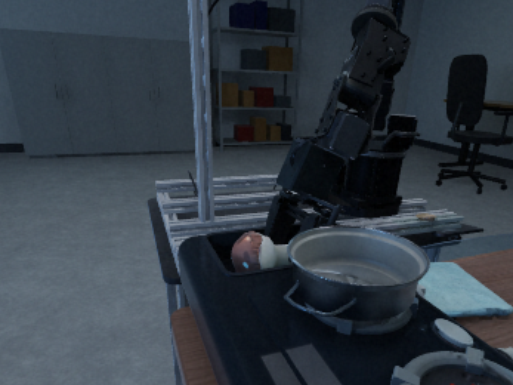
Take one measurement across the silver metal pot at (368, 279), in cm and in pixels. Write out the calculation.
Physical span ≈ 8.1 cm
Opposite edges: (292, 267), (419, 279)
Span in the image = √((419 - 292)² + (279 - 267)²) = 128 px
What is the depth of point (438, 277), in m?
0.409
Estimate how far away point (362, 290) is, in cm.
22.9
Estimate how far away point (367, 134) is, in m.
0.341
